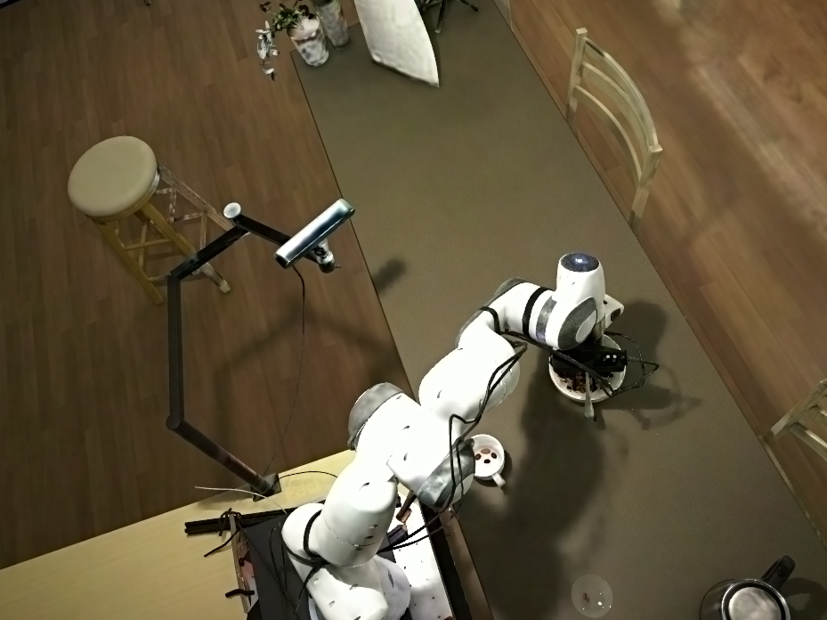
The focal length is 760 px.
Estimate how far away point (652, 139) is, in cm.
192.4
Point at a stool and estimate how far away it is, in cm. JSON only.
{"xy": [126, 188], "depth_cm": 265.1}
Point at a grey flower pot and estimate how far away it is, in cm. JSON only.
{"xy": [330, 1], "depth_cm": 223.1}
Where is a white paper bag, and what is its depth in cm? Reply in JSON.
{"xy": [407, 54], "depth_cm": 222.3}
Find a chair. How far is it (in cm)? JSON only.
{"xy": [644, 179], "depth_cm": 198.5}
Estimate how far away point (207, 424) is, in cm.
293.0
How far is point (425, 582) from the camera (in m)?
1.66
